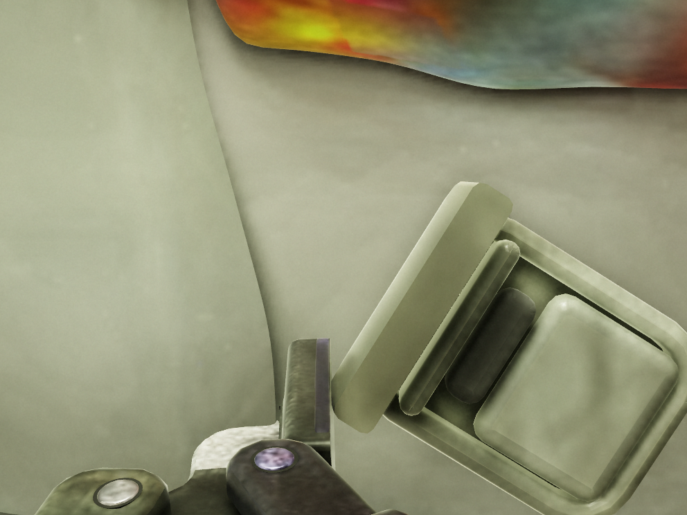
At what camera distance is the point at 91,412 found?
0.198 metres

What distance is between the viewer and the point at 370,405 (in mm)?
150

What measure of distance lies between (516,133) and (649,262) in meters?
0.040

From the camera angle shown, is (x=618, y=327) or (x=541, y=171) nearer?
(x=618, y=327)

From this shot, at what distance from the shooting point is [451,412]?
0.541ft

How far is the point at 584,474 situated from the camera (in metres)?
0.159

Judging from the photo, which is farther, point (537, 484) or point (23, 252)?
point (23, 252)

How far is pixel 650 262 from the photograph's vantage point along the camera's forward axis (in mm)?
202

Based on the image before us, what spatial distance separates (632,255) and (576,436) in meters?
0.057

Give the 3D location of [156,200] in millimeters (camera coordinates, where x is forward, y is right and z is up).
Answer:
(195, -37, 11)

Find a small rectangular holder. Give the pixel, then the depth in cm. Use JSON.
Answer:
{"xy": [546, 402], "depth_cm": 15.8}

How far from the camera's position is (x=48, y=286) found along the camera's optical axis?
19.2 cm

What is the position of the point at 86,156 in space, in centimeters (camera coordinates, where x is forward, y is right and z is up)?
(19.4, -5.1, 2.0)

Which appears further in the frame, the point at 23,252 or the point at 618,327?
the point at 23,252

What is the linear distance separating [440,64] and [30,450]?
0.115 m

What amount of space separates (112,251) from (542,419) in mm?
90

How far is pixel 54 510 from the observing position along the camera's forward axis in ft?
0.365

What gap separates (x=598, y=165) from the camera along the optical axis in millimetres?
196
